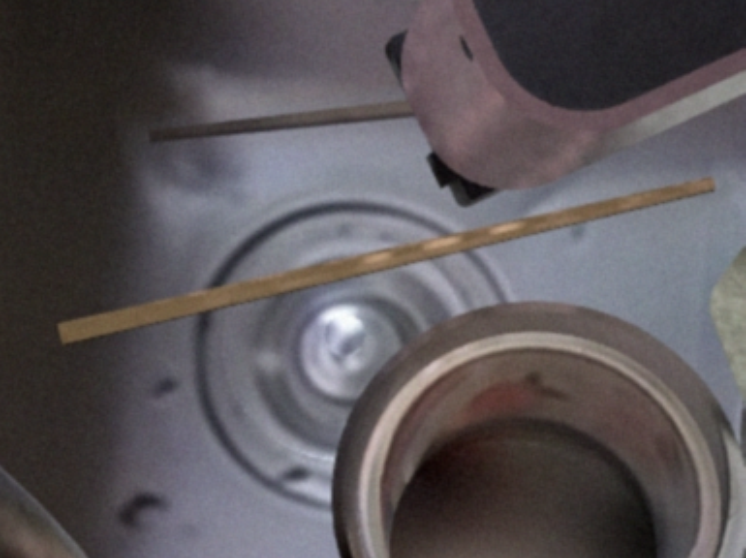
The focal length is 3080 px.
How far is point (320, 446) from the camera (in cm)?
104.9
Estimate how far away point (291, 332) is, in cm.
106.1
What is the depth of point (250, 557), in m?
1.041
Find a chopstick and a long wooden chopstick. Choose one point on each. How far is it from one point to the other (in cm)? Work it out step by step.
Chopstick: at (256, 126), depth ~ 108.2 cm
Long wooden chopstick: at (210, 301), depth ~ 105.9 cm
Offset across the image ~ 6.4 cm
Depth offset = 108.2 - 105.9 = 2.3 cm
Straight-line distance = sqrt(offset across the image**2 + depth offset**2) = sqrt(6.4**2 + 2.3**2) = 6.8 cm
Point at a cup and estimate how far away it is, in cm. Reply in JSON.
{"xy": [580, 491], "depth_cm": 103.0}
